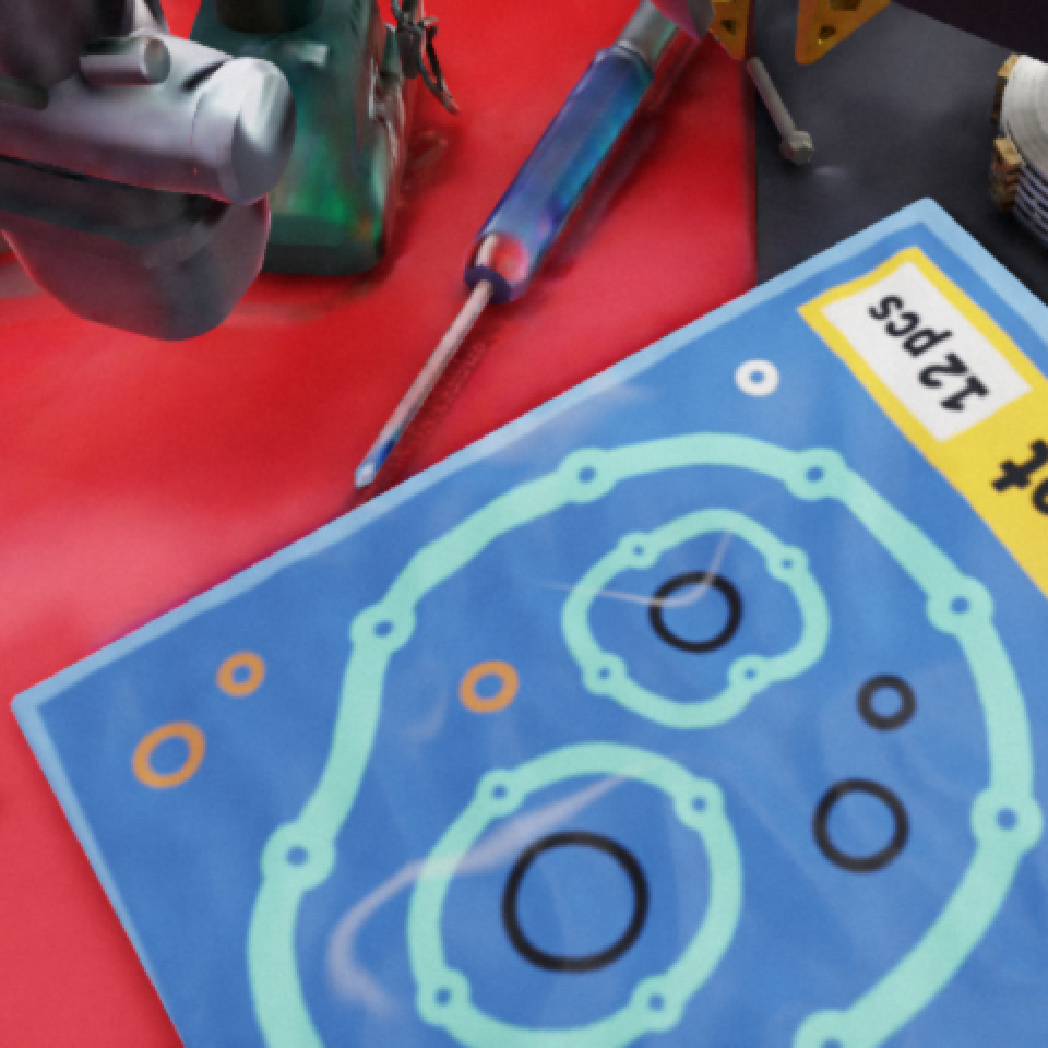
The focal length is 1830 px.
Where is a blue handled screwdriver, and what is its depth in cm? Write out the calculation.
Pixel: (634, 57)
Opposite edges: (478, 229), (540, 268)
Size in pixels = sqrt((540 - 478)^2 + (268 - 229)^2) = 73 px
Real size: about 2.3 cm
Distance = focal length * real size / size in pixels = 1830 * 2.3 / 73 = 57.7 cm
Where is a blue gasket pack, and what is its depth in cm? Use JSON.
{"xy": [638, 811], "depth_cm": 47.3}
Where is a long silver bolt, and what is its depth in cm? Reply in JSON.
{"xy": [798, 140], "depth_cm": 62.4}
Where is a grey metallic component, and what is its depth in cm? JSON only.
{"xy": [125, 201], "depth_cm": 40.7}
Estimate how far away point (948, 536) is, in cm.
52.5
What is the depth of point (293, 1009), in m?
0.441
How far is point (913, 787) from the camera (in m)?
0.474
